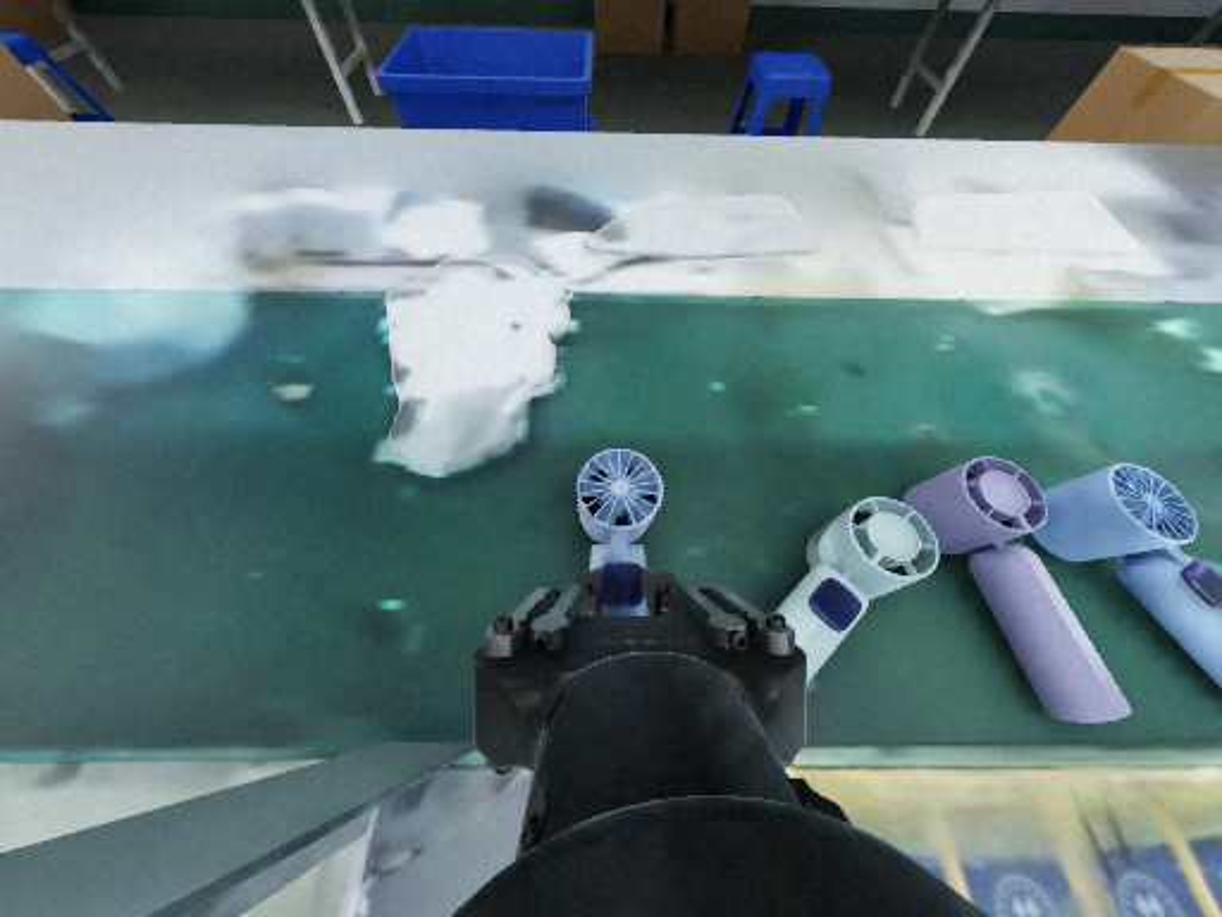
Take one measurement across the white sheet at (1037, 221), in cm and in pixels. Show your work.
Real size: about 25.7 cm
Opposite edges: (912, 218), (1118, 223)
Apparent size = sqrt((1118 - 912)^2 + (223 - 218)^2) = 206 px
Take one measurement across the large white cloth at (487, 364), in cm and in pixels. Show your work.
Real size: about 14.8 cm
Opposite edges: (391, 364), (556, 364)
Apparent size = 556 - 391 = 165 px
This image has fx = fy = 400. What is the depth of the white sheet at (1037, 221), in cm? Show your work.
Distance from the camera = focal length * real size / apparent size = 400 * 25.7 / 206 = 49.9 cm
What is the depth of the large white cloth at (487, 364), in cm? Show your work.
Distance from the camera = focal length * real size / apparent size = 400 * 14.8 / 165 = 35.9 cm
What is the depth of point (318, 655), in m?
0.25
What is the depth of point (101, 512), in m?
0.29
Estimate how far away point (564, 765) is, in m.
0.06
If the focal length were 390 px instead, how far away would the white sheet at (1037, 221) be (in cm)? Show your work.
Distance from the camera = focal length * real size / apparent size = 390 * 25.7 / 206 = 48.7 cm
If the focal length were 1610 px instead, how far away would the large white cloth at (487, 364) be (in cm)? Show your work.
Distance from the camera = focal length * real size / apparent size = 1610 * 14.8 / 165 = 144.4 cm
